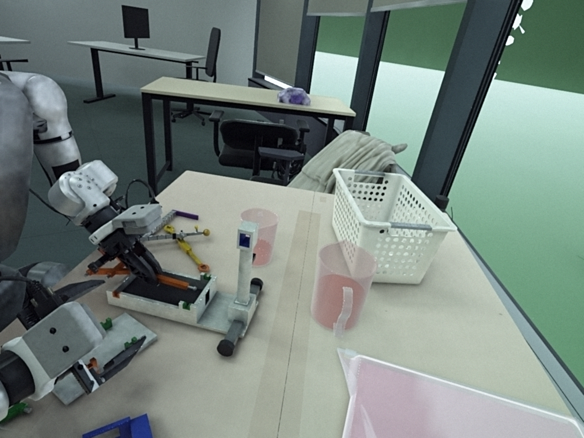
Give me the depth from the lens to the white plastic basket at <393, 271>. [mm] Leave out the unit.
675
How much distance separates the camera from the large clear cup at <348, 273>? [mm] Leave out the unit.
604
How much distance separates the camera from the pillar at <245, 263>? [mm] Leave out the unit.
496
